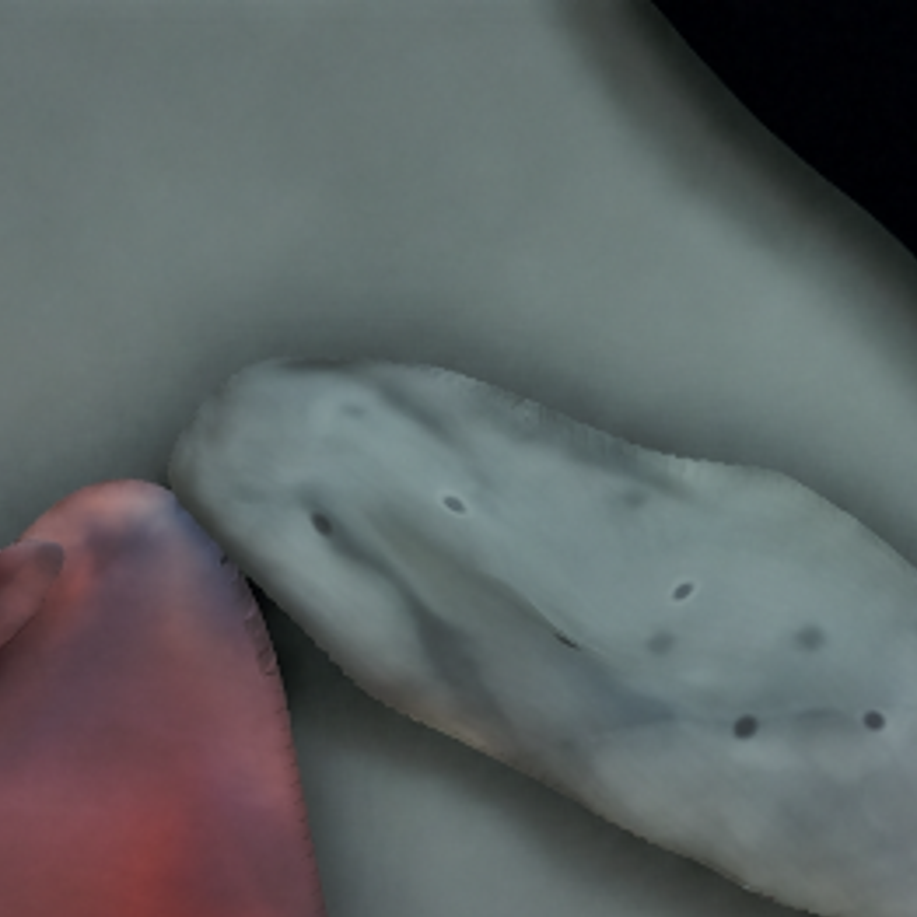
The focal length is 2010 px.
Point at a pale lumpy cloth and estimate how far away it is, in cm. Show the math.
Pixel: (834, 715)
Endpoints: (649, 842), (822, 497)
Apparent size = sqrt((822 - 649)^2 + (842 - 497)^2) = 386 px
Physical size: about 3.1 cm
Distance = focal length * physical size / apparent size = 2010 * 3.1 / 386 = 16.1 cm
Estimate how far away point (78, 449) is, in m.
0.17
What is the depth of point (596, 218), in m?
0.17
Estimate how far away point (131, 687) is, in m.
0.16
